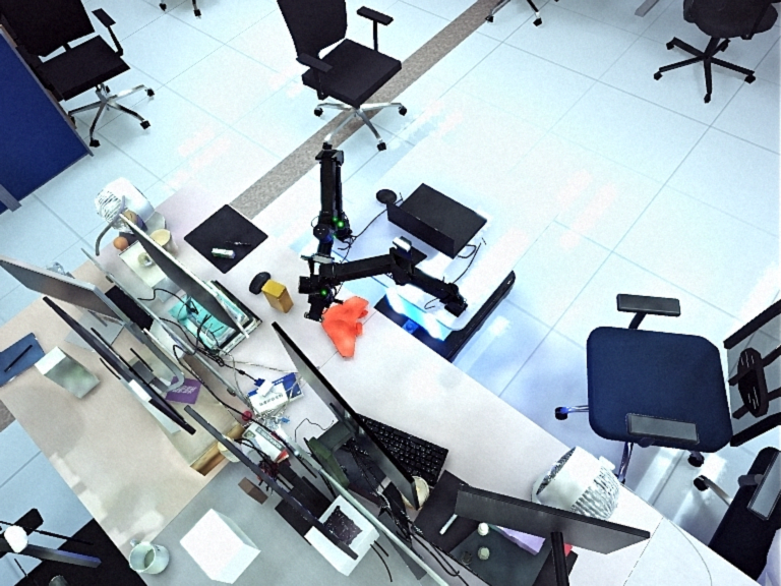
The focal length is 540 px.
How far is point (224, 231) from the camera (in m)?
2.40
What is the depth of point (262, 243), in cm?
235.1
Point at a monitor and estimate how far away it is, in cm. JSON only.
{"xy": [229, 313], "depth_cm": 175.0}
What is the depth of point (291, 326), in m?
2.12
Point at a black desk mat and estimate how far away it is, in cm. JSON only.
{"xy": [239, 226], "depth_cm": 241.0}
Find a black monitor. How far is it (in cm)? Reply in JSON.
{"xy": [331, 452], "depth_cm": 147.0}
